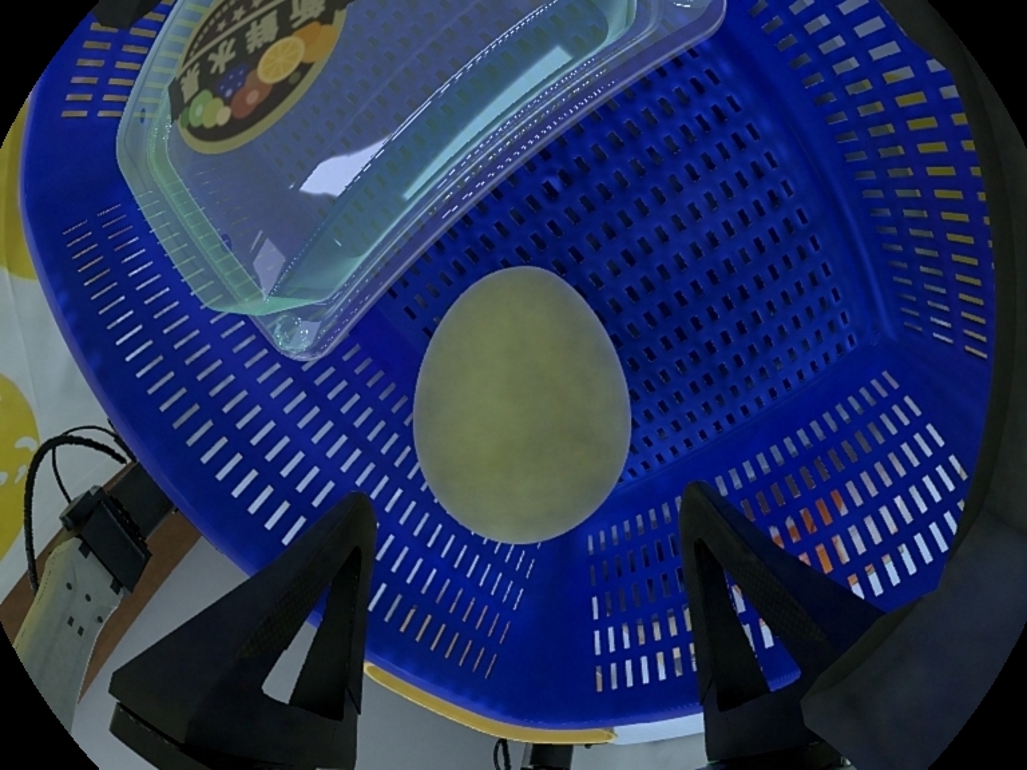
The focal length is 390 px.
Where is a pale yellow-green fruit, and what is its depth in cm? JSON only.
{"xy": [516, 420], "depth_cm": 9.0}
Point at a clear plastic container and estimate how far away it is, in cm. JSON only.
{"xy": [464, 111], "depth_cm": 6.6}
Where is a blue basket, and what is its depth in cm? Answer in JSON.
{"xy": [551, 615], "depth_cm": 16.2}
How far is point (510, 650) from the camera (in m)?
0.141
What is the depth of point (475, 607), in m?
0.140
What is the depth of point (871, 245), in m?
0.098
